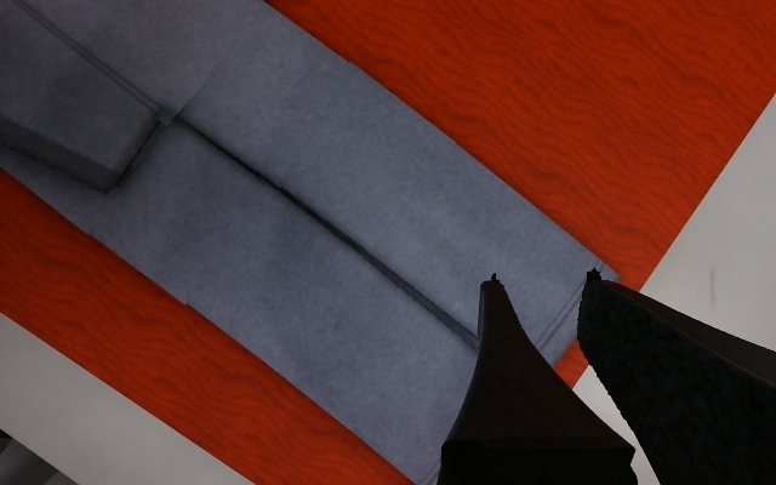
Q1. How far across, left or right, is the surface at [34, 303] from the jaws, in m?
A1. It comes to 0.260m to the left.

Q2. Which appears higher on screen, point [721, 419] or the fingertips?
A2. In the photo, the fingertips appear higher than point [721, 419].

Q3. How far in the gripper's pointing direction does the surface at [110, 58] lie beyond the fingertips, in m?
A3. Looks like 0.135m.

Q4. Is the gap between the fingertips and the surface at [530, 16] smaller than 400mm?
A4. Yes.

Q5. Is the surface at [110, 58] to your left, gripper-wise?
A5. Yes.

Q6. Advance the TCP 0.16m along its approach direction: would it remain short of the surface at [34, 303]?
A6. No.

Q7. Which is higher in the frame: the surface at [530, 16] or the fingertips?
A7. In the frame, the surface at [530, 16] appears higher than the fingertips.

